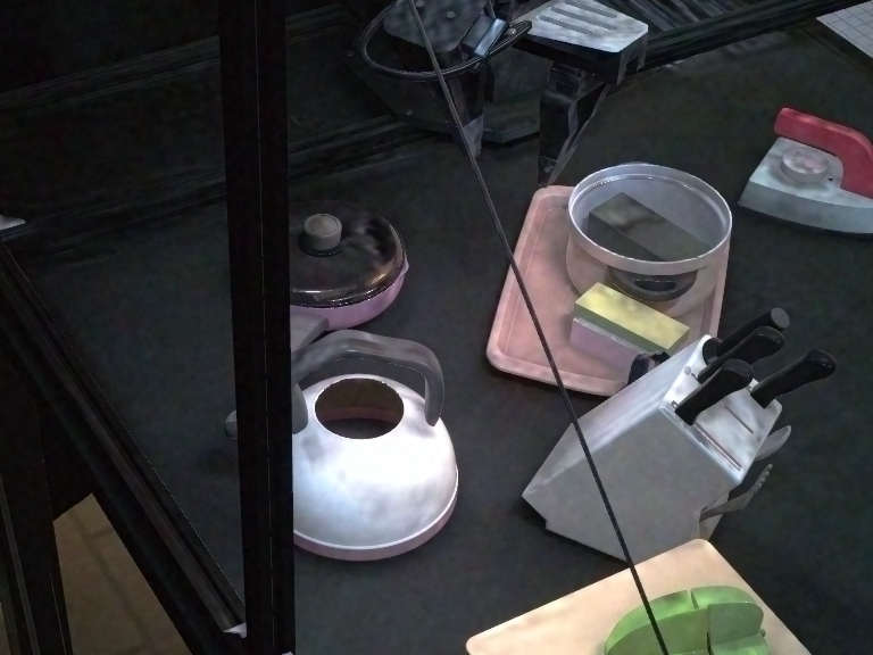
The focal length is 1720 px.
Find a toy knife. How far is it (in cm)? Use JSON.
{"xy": [743, 374], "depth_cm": 89.8}
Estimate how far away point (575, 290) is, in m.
1.216
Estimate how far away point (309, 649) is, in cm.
96.9
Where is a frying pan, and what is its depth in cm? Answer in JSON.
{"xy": [299, 318], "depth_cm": 113.8}
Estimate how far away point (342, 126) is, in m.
1.364
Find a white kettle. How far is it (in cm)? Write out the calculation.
Pixel: (366, 425)
Opposite edges: (373, 334), (376, 559)
Size in the image = √((376 − 373)² + (559 − 334)²) = 225 px
Actual size ≈ 13.5 cm
Distance from the camera = focal length × actual size / size in the image = 1720 × 13.5 / 225 = 103.2 cm
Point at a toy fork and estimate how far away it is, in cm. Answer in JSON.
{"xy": [741, 503], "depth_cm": 95.6}
